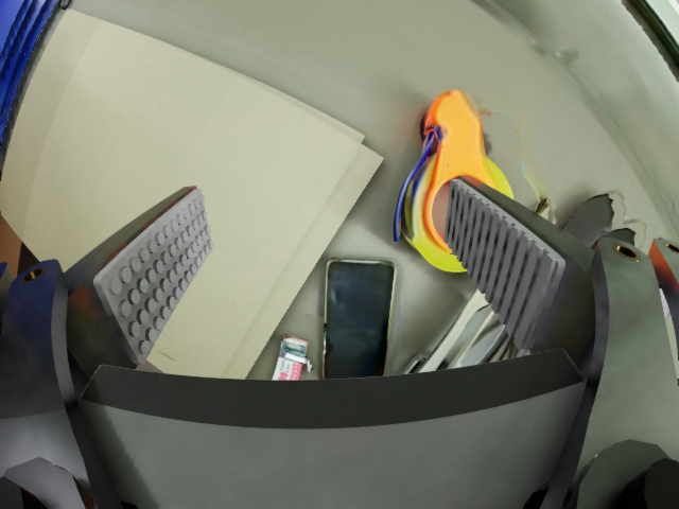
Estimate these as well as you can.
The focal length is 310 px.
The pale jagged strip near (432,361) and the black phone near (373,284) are 4.3 in apart.
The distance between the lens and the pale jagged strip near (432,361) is 12.4 in.
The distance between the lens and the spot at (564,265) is 1.7 in.
